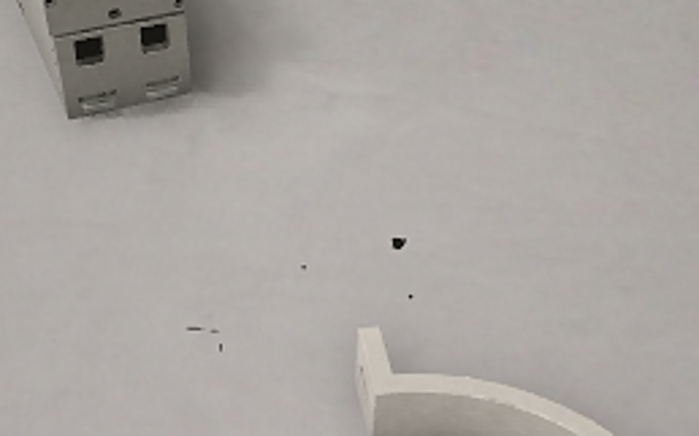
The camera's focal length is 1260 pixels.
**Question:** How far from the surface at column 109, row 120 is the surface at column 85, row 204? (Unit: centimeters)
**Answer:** 3.2 cm

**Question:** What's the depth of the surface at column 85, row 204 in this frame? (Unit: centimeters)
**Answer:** I'd estimate 33.0 cm.

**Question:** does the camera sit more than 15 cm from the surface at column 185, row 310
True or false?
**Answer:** true

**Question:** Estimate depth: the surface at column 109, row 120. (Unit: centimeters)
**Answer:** It's about 35.2 cm away.

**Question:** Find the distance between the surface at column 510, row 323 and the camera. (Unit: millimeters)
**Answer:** I'd estimate 306 mm.

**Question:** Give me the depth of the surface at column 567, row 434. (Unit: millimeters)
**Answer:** It's roughly 261 mm from the lens.

